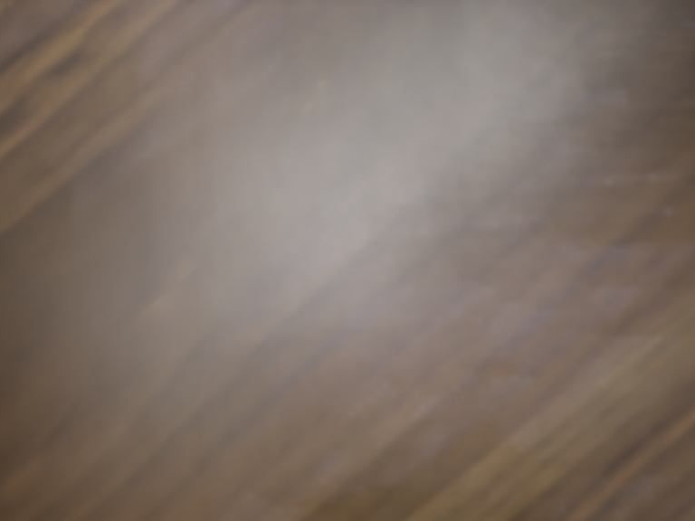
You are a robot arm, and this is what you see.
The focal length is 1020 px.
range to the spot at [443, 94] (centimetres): 16.7
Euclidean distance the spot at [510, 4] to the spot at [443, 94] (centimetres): 1.9
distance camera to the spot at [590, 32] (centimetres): 16.6
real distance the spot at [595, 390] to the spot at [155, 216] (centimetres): 7.7
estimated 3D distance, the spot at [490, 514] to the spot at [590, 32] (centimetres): 8.1
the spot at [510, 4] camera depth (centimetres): 16.7
